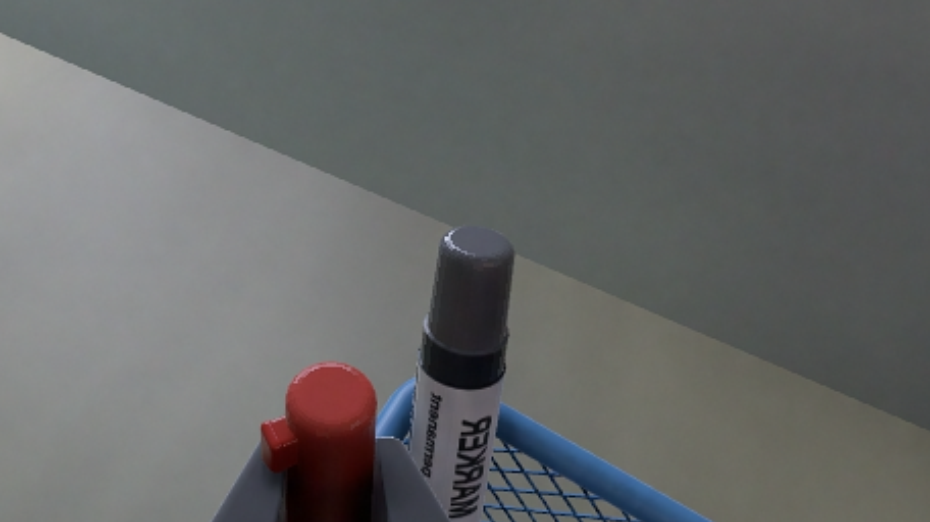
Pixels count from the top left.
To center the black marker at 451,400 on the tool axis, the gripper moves 21 mm to the right and 21 mm down.
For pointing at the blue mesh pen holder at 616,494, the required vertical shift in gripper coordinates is down.
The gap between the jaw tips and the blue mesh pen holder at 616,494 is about 78 mm.
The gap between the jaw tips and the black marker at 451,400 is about 48 mm.
